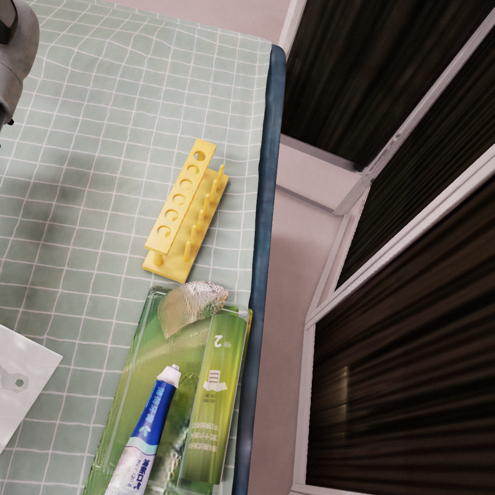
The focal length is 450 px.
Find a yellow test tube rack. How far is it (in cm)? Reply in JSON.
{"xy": [171, 242], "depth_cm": 69.3}
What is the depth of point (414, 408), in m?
0.773
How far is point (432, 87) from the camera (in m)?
1.177
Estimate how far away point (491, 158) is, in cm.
68.9
